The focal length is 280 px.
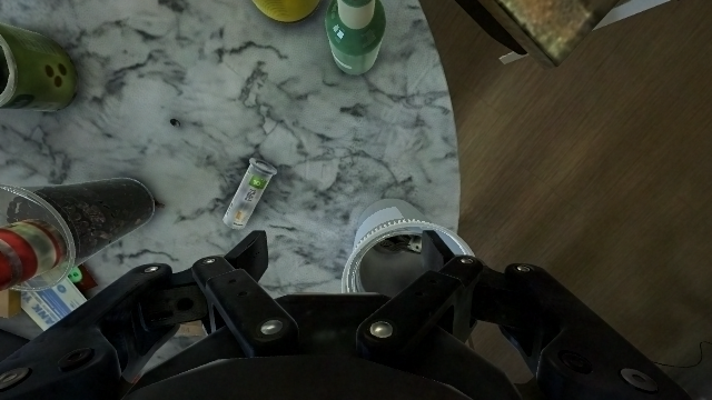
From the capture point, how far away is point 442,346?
6.7 centimetres

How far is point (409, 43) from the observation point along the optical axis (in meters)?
0.310

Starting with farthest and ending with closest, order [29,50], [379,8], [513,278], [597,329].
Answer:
1. [29,50]
2. [379,8]
3. [513,278]
4. [597,329]

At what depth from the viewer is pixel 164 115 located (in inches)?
12.85

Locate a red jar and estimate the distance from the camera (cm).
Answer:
(35, 249), 21.1 cm

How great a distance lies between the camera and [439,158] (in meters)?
0.343

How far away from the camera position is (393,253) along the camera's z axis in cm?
37.1

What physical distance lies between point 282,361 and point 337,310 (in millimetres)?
53

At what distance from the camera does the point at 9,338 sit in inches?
15.48

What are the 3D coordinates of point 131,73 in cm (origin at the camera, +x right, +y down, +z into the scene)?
(-25.5, -14.3, 31.5)

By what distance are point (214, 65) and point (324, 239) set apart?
0.243m

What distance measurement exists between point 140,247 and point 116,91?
0.639 feet

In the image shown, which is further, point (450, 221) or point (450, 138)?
point (450, 221)

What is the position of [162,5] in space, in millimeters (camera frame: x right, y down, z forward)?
(-207, -210, 298)

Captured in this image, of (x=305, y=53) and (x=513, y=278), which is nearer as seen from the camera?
(x=513, y=278)

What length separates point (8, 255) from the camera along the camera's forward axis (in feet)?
0.646

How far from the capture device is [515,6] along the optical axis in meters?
0.327

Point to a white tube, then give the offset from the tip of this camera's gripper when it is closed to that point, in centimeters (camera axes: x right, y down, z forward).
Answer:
(233,216), offset (-14.0, -0.4, 16.4)

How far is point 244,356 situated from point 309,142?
11.58 inches

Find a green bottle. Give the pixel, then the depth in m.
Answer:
[352, 22], 0.190 m
